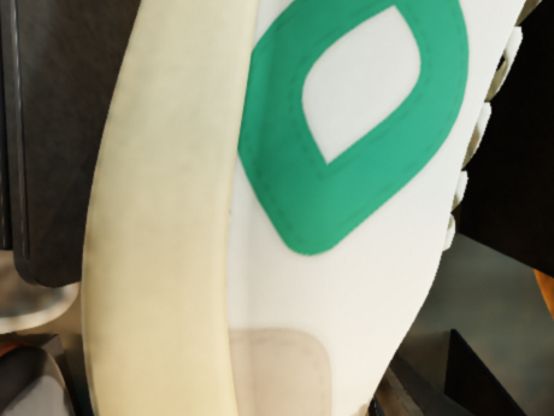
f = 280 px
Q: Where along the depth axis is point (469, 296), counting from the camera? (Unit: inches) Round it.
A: Somewhere near 8 inches.
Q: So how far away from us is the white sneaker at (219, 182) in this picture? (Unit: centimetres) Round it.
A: About 4 centimetres from the camera.
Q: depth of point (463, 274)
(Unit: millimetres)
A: The depth is 203 millimetres.
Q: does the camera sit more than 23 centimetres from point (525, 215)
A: nope
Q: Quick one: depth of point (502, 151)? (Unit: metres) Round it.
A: It's roughly 0.15 metres from the lens.
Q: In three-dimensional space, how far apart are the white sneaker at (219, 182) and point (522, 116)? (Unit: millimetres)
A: Looks like 173 millimetres.
